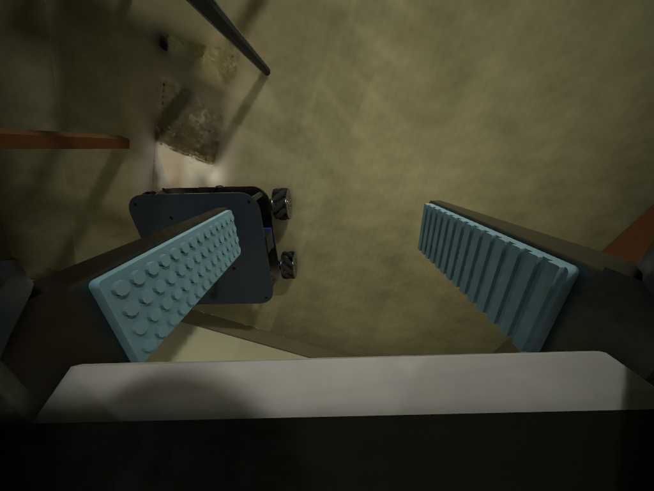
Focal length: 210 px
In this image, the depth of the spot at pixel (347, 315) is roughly 1.313 m.
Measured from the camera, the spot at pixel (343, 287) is 1.222 m away.
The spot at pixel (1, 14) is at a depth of 0.738 m.
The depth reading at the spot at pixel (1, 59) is 0.791 m.
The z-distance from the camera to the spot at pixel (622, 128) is 0.871 m.
